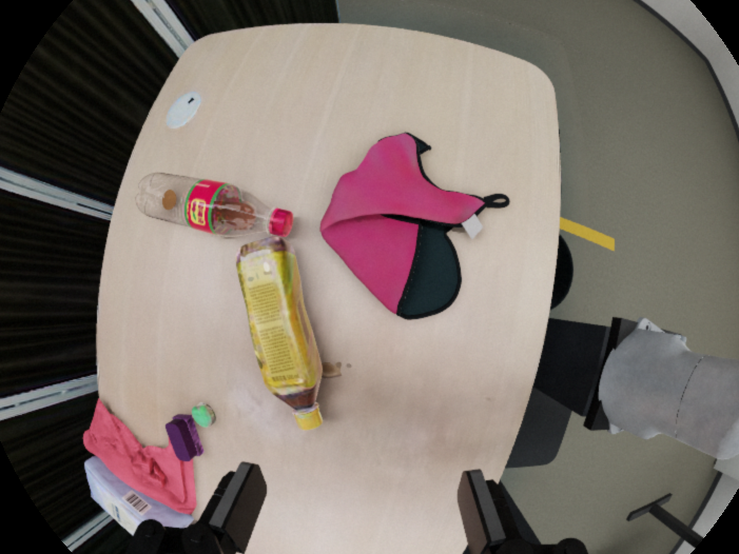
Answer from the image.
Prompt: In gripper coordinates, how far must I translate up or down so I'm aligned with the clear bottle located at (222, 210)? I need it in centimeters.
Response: The gripper's vertical error to the clear bottle located at (222, 210), expressed in its own frame, is 12 centimeters up.

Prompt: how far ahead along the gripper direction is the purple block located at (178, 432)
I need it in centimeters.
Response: Still 15 centimeters.

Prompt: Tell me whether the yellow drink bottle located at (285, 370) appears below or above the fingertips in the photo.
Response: The yellow drink bottle located at (285, 370) appears above the fingertips in the photo.

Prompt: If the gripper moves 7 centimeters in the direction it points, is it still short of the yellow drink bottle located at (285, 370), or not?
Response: Yes.

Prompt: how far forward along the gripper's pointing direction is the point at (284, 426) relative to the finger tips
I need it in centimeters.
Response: About 19 centimeters.

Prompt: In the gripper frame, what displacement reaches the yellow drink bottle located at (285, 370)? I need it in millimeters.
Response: Move 87 millimeters to the left, 37 millimeters down and 157 millimeters forward.

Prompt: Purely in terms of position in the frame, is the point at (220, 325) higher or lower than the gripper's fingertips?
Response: In the frame, the point at (220, 325) appears higher than the gripper's fingertips.

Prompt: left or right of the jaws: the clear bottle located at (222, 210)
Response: Going by the photo, left.

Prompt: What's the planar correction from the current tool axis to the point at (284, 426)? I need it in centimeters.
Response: In the end effector's frame, pointing the fingers straight at the point at (284, 426) calls for a shift of 12 centimeters to the left and 14 centimeters down.

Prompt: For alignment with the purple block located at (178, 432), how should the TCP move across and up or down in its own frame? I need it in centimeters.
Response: The alignment correction needed for the purple block located at (178, 432) in the end effector's frame is 27 centimeters to the left and 16 centimeters down.

